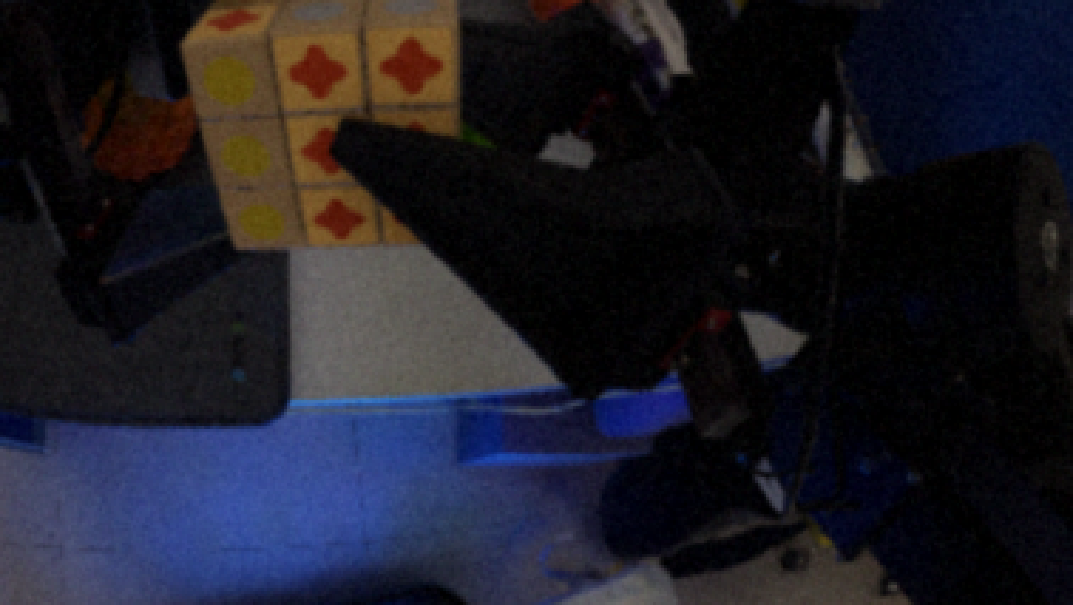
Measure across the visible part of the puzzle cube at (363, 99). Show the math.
Actual size ≈ 5.7 cm
Opposite edges: (193, 104), (459, 97)
Size in the image = √((459 - 193)² + (104 - 97)²) = 266 px
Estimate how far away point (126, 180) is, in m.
0.47
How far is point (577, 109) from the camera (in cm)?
20.6
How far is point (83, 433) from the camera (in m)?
1.03
